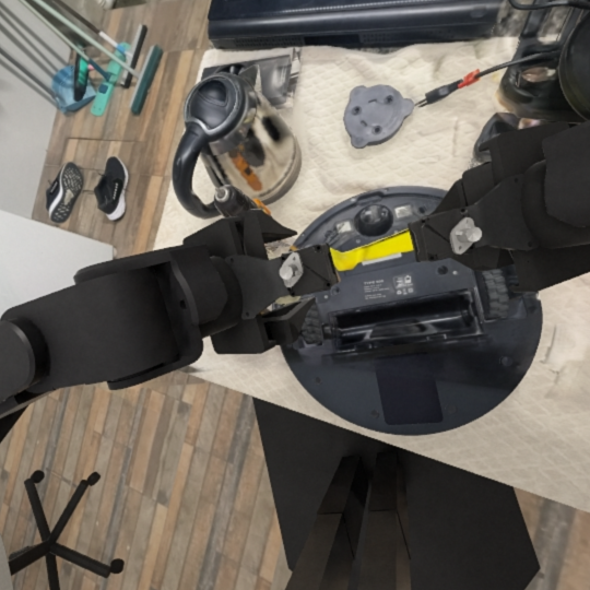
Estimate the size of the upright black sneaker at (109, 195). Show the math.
Actual size ≈ 30.4 cm
Edges: (107, 217), (114, 156)
Apparent size = sqrt((114 - 107)^2 + (217 - 156)^2) = 61 px
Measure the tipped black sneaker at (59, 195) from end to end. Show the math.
Actual size ≈ 30.7 cm
Edges: (50, 219), (72, 162)
Apparent size = sqrt((72 - 50)^2 + (219 - 162)^2) = 61 px
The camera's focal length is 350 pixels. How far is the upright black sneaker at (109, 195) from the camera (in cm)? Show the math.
Distance from the camera = focal length * actual size / apparent size = 350 * 30.4 / 61 = 174.4 cm
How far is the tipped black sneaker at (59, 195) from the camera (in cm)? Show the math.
Distance from the camera = focal length * actual size / apparent size = 350 * 30.7 / 61 = 176.1 cm
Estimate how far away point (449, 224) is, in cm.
19.4
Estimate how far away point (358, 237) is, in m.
0.494
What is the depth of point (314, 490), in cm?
100.3
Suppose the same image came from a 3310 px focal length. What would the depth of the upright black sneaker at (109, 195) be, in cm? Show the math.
Distance from the camera = focal length * actual size / apparent size = 3310 * 30.4 / 61 = 1649.6 cm
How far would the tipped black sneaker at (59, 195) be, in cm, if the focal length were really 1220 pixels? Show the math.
Distance from the camera = focal length * actual size / apparent size = 1220 * 30.7 / 61 = 614.0 cm
